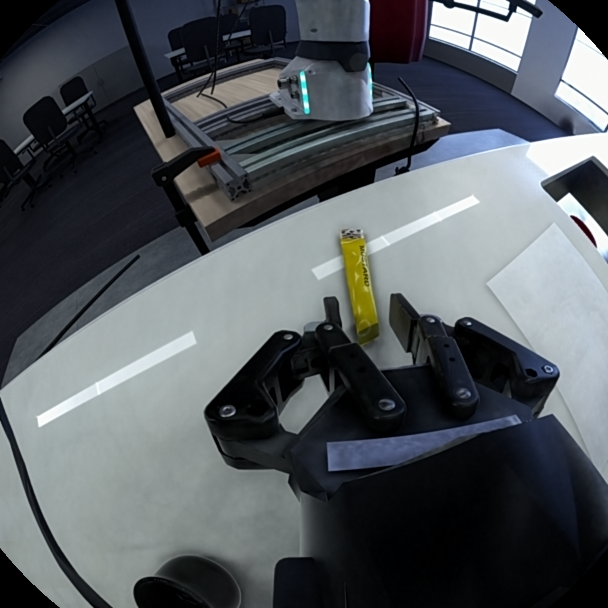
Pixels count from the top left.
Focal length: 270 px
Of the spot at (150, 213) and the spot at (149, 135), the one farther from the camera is the spot at (150, 213).
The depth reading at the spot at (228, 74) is 69 cm.
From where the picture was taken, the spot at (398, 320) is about 15 cm away.
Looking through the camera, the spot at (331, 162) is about 40 cm away.
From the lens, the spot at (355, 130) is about 39 cm away.
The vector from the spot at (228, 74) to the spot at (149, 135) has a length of 42 cm.
